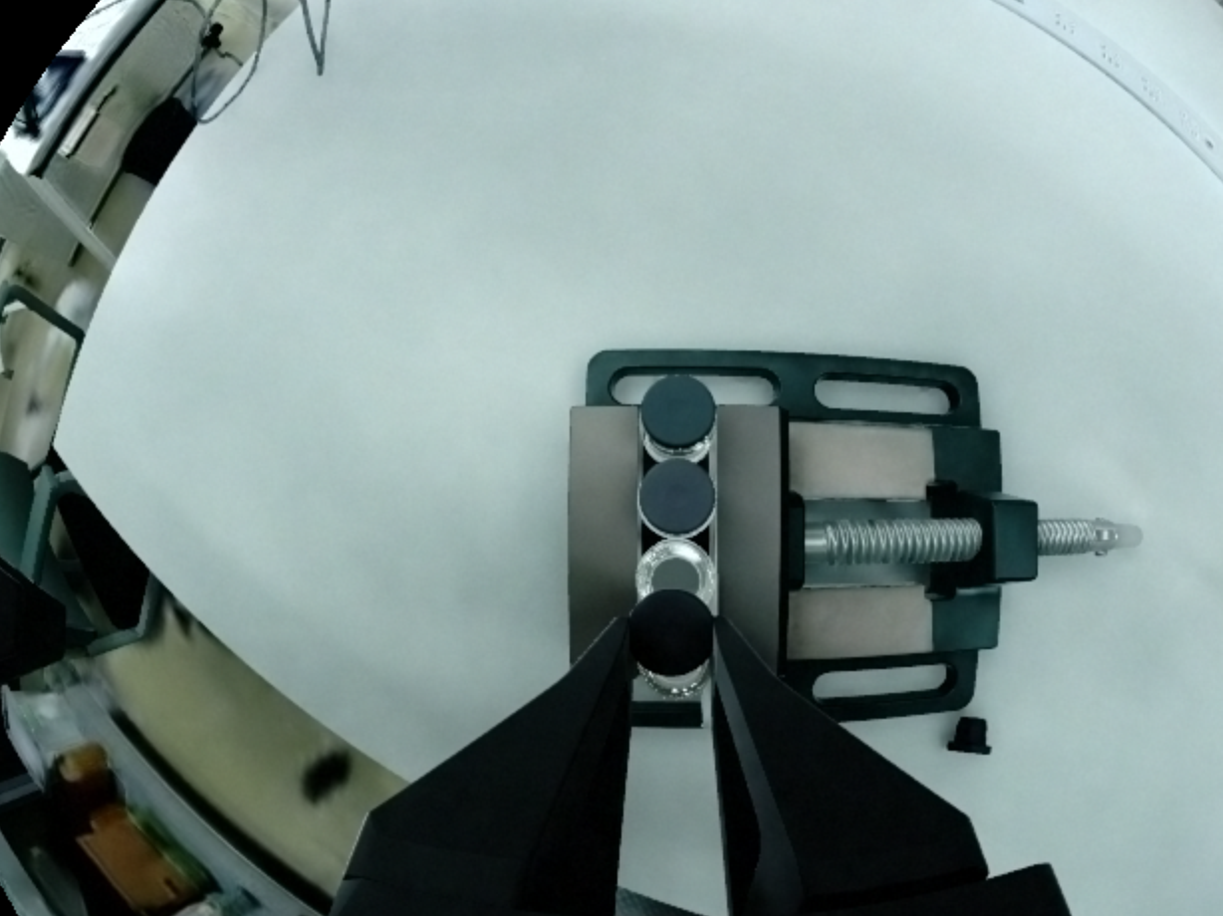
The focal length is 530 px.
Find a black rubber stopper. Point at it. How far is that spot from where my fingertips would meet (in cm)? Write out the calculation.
Where the fingertips would meet: at (671, 637), depth ≈ 11.6 cm
Black rubber stopper: at (668, 614), depth ≈ 10.9 cm
Forward = object depth - fingertip depth = 10.9 - 11.6 = -0.7 cm
Right of the fingertips ≈ -0.1 cm
Down from the fingertips ≈ -0.7 cm
Distance = √(forward² + right² + down²) = √((-0.7)² + (-0.1)² + (-0.7)²) = 1.0 cm
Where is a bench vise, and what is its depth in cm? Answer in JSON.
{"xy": [769, 522], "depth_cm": 14.5}
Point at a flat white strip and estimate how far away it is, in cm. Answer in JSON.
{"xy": [1016, 8], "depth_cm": 19.4}
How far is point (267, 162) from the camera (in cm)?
19.3
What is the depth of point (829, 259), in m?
0.191
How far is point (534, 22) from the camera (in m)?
0.195
